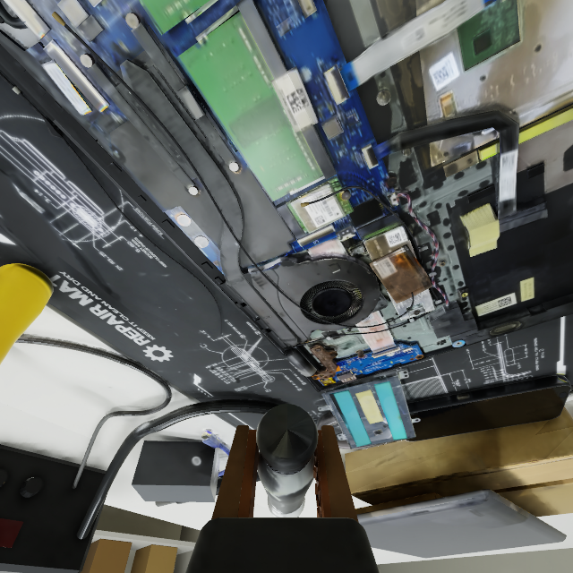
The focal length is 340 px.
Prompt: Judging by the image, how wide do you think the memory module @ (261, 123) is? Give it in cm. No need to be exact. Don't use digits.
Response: Three centimetres

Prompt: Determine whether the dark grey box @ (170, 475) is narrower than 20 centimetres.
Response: Yep

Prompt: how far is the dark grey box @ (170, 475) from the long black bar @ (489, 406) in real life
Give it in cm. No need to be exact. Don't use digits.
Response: Thirty-six centimetres

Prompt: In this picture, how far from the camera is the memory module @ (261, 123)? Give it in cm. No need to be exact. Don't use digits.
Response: Fourteen centimetres

